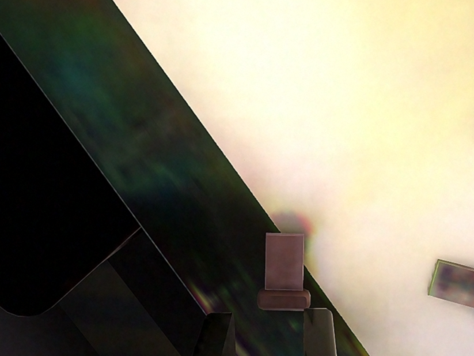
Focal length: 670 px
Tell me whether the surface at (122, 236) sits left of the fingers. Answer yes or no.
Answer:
yes
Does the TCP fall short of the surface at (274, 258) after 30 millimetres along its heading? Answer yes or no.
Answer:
no
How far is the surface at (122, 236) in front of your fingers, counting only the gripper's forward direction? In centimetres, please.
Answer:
41.0 centimetres
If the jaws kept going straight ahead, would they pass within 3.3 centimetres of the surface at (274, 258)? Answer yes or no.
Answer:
yes
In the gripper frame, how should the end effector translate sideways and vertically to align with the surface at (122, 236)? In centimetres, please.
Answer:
left by 15.1 centimetres, then down by 10.5 centimetres
